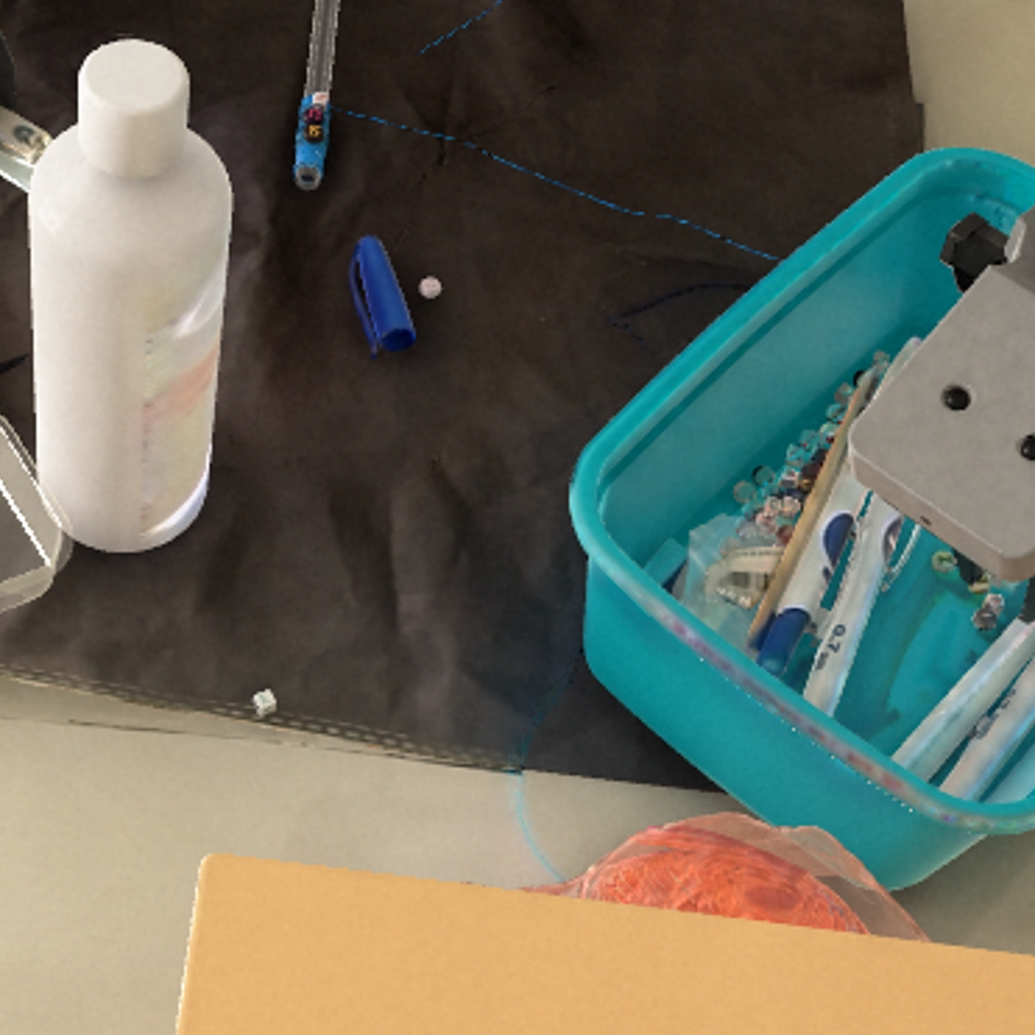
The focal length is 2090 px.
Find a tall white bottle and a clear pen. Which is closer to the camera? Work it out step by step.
Tall white bottle: at (110, 277), depth ≈ 49.3 cm
Clear pen: at (313, 104), depth ≈ 69.2 cm
Compare the depths: 49.3 < 69.2
Closer to the camera: tall white bottle
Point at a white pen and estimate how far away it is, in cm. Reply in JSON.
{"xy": [846, 631], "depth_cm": 58.5}
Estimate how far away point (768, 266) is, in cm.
69.1
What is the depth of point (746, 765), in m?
0.544
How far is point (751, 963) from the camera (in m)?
0.381
